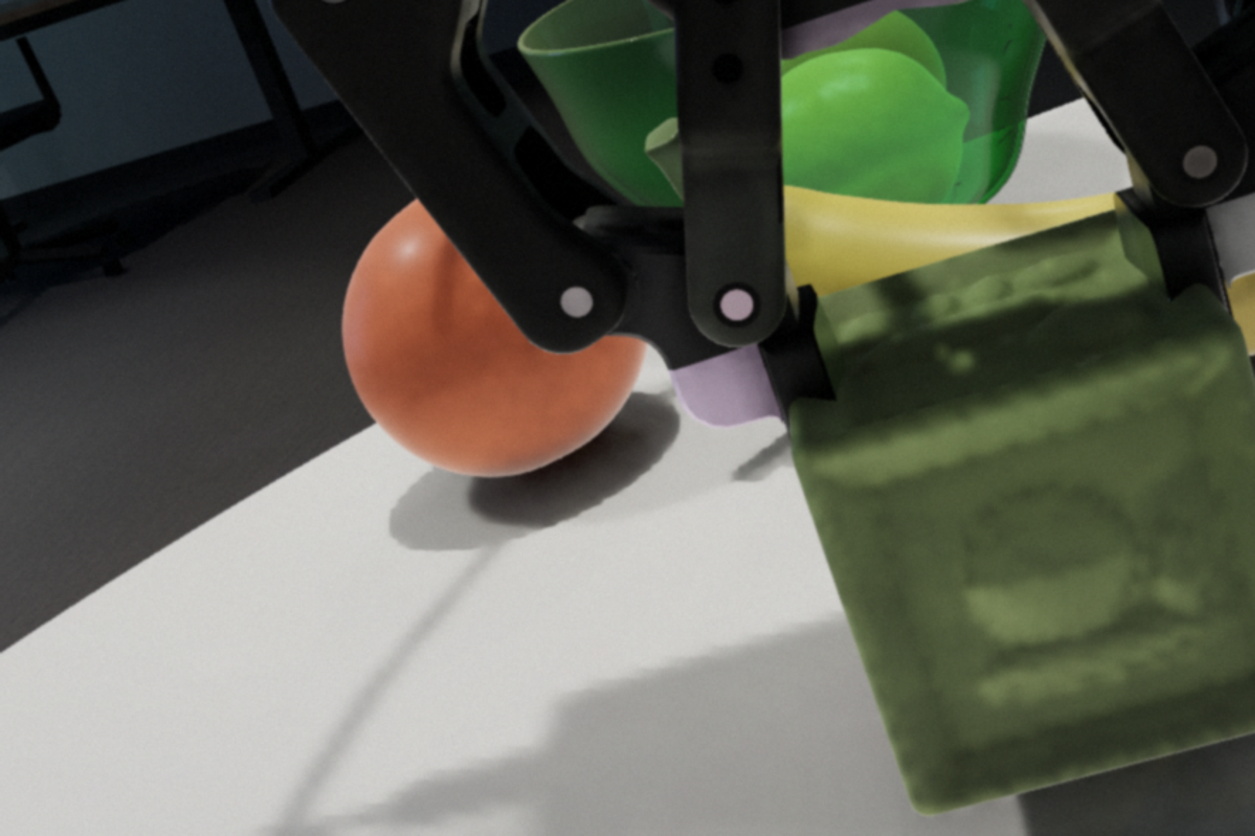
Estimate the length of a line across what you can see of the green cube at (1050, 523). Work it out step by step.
True size: about 7.3 cm
Opposite edges: (979, 249), (1114, 769)
Apparent size = sqrt((1114 - 979)^2 + (769 - 249)^2) = 537 px
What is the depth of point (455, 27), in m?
0.201
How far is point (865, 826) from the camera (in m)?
0.247
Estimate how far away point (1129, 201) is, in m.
0.221
